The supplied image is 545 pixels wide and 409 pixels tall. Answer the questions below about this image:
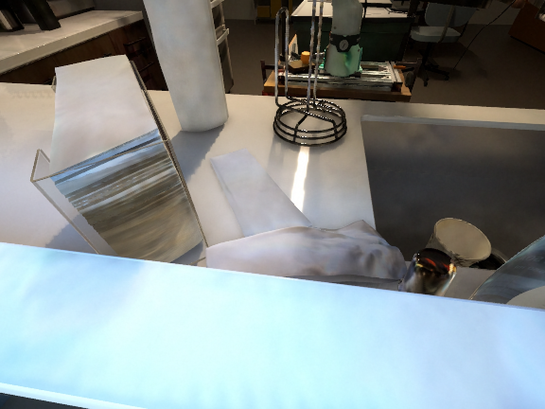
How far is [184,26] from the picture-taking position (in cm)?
44.9

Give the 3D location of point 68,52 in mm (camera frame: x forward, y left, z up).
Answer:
(1229, 938, 703)

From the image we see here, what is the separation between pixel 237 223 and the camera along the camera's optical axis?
381 millimetres

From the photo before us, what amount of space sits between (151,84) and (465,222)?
2012 mm

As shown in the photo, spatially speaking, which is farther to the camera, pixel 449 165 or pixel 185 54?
pixel 449 165

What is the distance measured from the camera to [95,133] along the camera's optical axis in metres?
0.216

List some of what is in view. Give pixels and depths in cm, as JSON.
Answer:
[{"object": "black wire paper towel stand", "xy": [280, 109], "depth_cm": 57.4}, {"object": "flat white paper sheet", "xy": [262, 206], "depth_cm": 40.1}, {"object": "white paper towel roll", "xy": [192, 41], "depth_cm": 46.5}]

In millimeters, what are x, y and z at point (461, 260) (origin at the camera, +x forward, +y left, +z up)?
(396, -310, -93)

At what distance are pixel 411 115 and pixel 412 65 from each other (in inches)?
26.12

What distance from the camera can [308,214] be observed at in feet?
1.270

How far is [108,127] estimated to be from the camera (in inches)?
8.72

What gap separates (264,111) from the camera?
2.081 ft

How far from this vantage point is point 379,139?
64.6 cm

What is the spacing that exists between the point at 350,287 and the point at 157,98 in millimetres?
723

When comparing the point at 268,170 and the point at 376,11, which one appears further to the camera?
the point at 376,11

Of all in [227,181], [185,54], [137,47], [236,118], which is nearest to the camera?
[227,181]

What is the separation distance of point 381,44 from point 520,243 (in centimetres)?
104.0

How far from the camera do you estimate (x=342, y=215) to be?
382 mm
